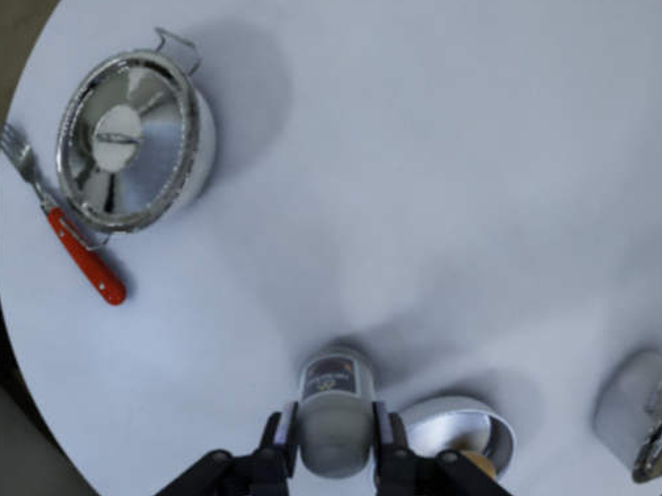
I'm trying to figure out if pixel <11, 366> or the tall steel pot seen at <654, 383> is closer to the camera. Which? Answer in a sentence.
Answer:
Looking at pixel <11, 366> and the tall steel pot seen at <654, 383>, what sits nearer the lens is the tall steel pot seen at <654, 383>.
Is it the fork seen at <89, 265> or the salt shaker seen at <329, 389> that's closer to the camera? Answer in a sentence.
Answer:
In the depth comparison of the fork seen at <89, 265> and the salt shaker seen at <329, 389>, the closer one is the salt shaker.
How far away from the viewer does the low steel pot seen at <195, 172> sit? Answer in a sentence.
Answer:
The low steel pot seen at <195, 172> has a depth from the camera of 164 mm.
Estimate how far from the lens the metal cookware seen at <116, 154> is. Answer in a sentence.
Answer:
The camera is separated from the metal cookware seen at <116, 154> by 149 mm.
